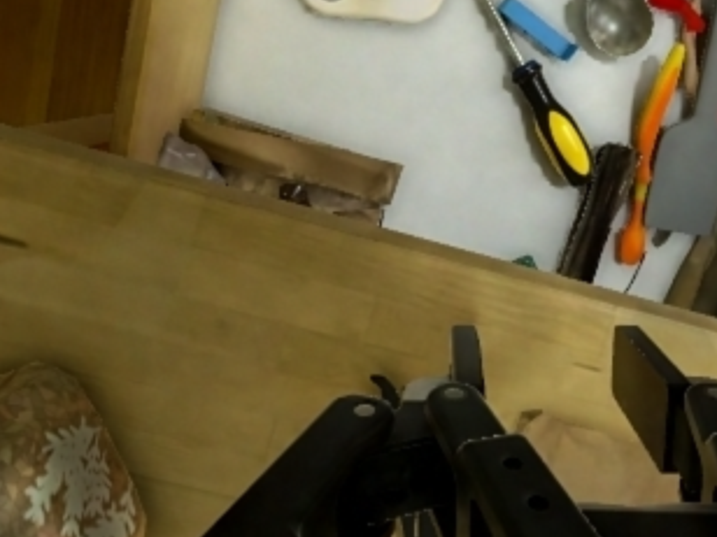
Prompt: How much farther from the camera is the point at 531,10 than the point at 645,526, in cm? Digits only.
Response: 27.8

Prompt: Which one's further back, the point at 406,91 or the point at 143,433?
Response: point at 406,91

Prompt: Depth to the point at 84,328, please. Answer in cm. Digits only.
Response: 27.0

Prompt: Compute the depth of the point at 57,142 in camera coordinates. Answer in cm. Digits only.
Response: 25.7

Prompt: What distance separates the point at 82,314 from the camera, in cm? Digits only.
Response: 26.8

